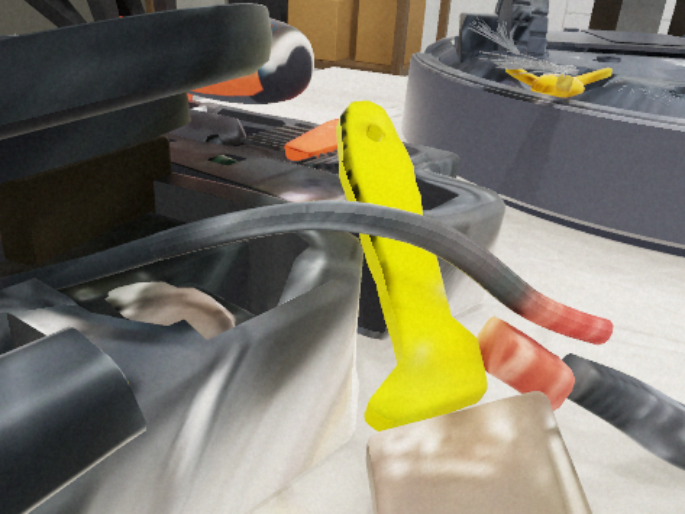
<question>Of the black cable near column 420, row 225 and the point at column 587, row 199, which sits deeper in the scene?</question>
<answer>The point at column 587, row 199</answer>
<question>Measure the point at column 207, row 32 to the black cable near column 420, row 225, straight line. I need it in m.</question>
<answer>~0.061 metres</answer>
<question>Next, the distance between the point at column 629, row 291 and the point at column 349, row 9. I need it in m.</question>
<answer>~1.987 metres</answer>
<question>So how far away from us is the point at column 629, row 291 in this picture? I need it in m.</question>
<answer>~0.233 metres</answer>
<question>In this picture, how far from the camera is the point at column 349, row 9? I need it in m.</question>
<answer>~2.032 metres</answer>
